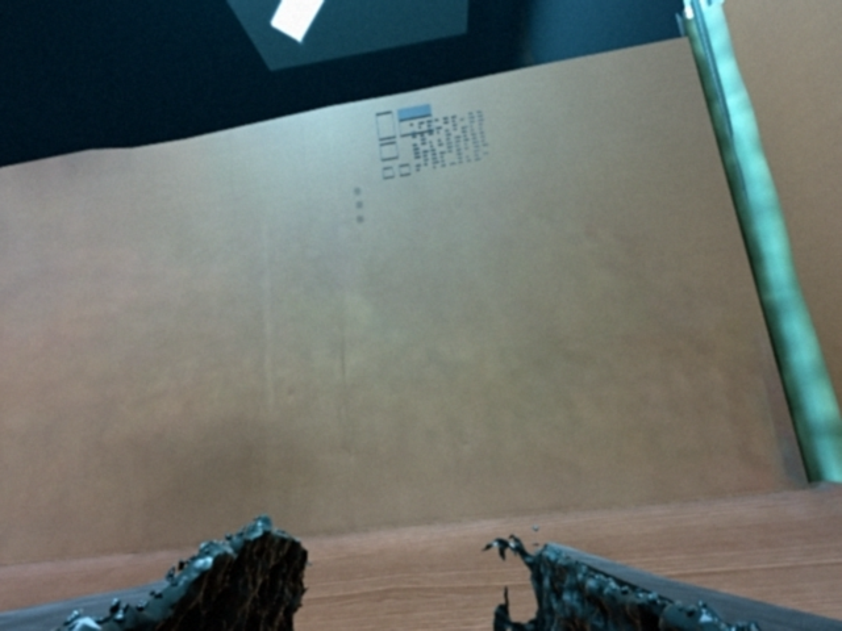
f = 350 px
(1) What's the straight-line gap from fingertip to pixel (450, 619)? Answer in inches. Answer in JSON.
Solution: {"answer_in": 14.2}
